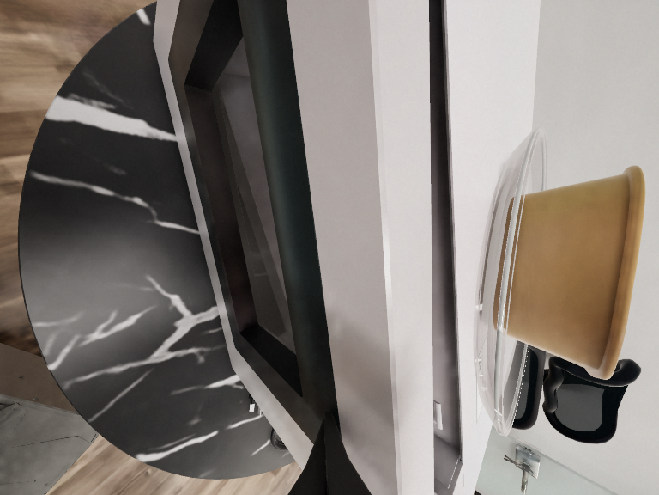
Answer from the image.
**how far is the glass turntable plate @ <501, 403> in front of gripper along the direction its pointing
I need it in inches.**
I'd say 0.4 inches.

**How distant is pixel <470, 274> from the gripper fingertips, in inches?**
The gap is 4.3 inches.

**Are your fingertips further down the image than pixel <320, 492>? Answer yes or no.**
No.

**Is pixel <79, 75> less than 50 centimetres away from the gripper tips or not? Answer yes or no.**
yes

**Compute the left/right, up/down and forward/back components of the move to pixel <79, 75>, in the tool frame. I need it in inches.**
The gripper should go 8.3 inches to the left, 8.9 inches up and 3.8 inches forward.

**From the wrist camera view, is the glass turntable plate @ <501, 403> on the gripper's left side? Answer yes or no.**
no

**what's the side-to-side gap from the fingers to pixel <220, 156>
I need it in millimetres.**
Looks like 92 millimetres to the left.

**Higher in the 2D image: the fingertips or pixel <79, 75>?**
In the 2D image, pixel <79, 75> appears higher than the fingertips.

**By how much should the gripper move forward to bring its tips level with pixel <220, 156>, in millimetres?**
Approximately 90 millimetres.

